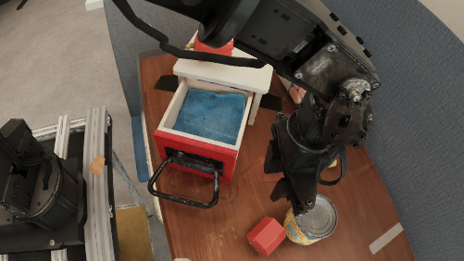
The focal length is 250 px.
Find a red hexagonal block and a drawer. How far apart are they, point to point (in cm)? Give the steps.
Red hexagonal block: pixel (264, 242), depth ≈ 30.4 cm
Drawer: pixel (179, 154), depth ≈ 32.7 cm
Offset in the image plane ≈ 16.2 cm
Depth offset = 32.7 − 30.4 = 2.3 cm
Straight-line distance = √(offset in the image plane² + depth offset²) = √(16.2² + 2.3²) = 16.4 cm
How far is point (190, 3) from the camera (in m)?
0.08
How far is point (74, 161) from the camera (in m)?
0.33
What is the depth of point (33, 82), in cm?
127.3
